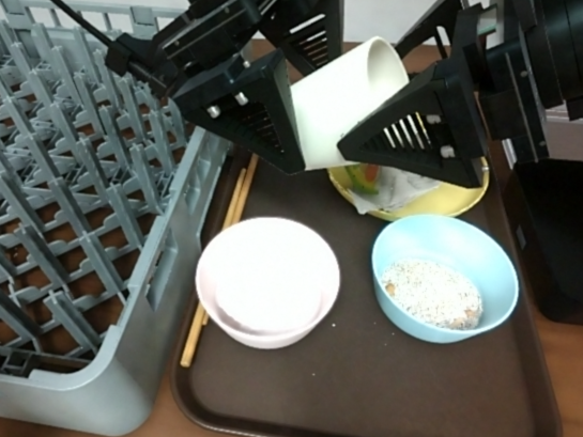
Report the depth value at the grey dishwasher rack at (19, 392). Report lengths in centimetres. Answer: Approximately 24.4 cm.
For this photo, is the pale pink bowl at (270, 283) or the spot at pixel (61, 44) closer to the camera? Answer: The pale pink bowl at (270, 283), it seems.
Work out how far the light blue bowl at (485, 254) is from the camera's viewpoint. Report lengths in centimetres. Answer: It's roughly 38.1 cm from the lens.
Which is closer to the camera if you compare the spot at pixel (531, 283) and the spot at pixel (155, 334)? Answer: The spot at pixel (155, 334) is nearer the lens.
